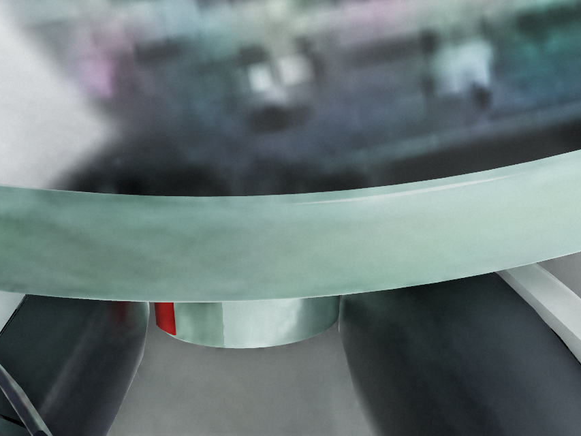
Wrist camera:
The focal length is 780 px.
Operator: Tell me the distance from the viewpoint to the surface at column 530, row 145. [centimeters]
Robot: About 6.4 centimetres from the camera.
Operator: How far does the camera sit from the surface at column 370, row 102, in centimeters?
Robot: It's roughly 6.2 centimetres from the lens.
Operator: Distance of the surface at column 54, row 233 from the lens, in centimeters?
Robot: Looks like 6.3 centimetres.
Operator: Say the depth of the surface at column 165, row 273. [centimeters]
Robot: The depth is 6.6 centimetres.
Operator: Could you estimate how far the surface at column 547, row 355 is from the camera, in centimeters?
Robot: 8.1 centimetres from the camera.
Operator: How far back from the lens is the surface at column 103, row 273, in centimeters?
Robot: Somewhere near 6.6 centimetres.
Operator: How far away from the viewer does the surface at column 18, row 194 sit, in centimeters?
Robot: Maybe 6.1 centimetres.
